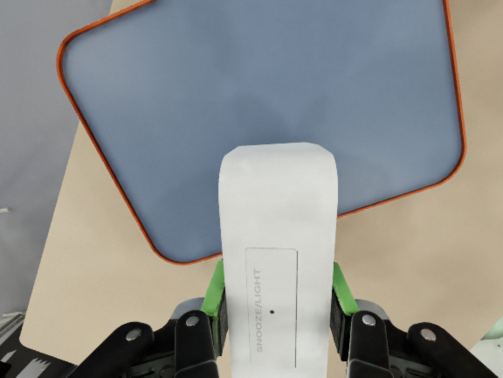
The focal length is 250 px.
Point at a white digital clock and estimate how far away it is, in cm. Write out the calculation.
Position in the image: (264, 179)
Edges: (223, 260), (333, 260)
Apparent span = 333 − 223 = 110 px
Physical span ≈ 4.5 cm
Distance from the camera = focal length × physical span ÷ apparent span = 250 × 4.5 ÷ 110 = 10.2 cm
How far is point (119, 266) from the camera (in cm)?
32.0
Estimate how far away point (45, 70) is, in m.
1.079
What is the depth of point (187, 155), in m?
0.187
